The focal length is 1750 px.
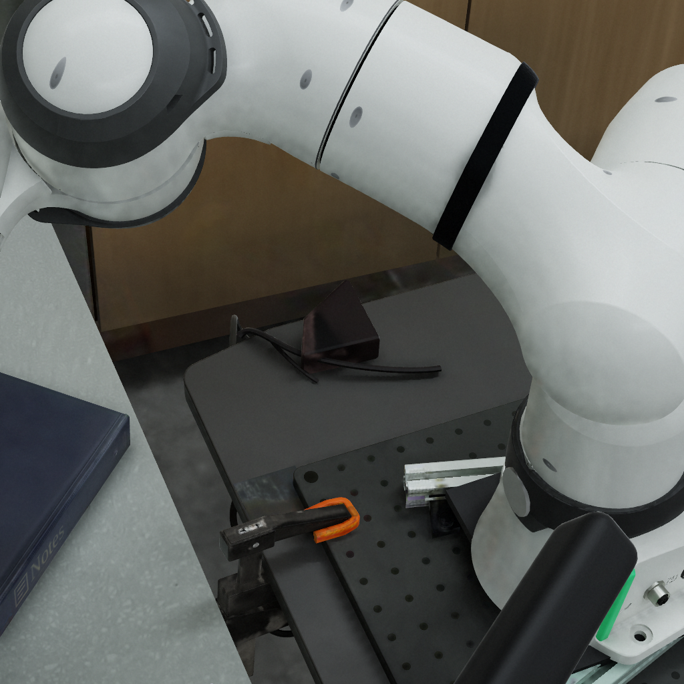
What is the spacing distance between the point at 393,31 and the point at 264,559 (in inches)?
18.61

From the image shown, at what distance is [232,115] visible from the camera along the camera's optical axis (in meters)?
0.993

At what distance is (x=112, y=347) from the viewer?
2.369 metres

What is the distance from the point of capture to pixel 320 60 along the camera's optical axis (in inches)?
38.14

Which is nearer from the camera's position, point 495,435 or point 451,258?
point 495,435

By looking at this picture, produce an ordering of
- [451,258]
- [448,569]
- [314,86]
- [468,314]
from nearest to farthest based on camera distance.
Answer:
1. [314,86]
2. [448,569]
3. [468,314]
4. [451,258]

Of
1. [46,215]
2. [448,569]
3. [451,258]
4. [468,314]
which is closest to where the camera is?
[46,215]

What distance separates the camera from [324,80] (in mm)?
970

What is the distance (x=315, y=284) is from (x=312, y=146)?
51.66 inches

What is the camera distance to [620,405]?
0.933 m

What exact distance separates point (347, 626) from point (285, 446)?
0.547 feet

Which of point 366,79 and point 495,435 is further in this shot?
point 495,435

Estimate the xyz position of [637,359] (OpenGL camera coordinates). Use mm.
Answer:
(154, -9, -913)

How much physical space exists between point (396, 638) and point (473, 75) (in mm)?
450

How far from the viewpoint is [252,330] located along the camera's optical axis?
56.10 inches

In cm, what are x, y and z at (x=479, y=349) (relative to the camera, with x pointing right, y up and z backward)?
(11.3, -0.6, -144.0)

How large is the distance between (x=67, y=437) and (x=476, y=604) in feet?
1.108

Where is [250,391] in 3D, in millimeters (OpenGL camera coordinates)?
(-73, -39, -1397)

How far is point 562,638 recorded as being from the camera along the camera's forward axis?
66.7 centimetres

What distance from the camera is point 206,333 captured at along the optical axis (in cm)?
241.2

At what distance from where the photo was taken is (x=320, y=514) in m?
1.282

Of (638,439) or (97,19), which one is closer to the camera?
(97,19)

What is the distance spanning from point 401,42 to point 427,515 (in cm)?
45.3
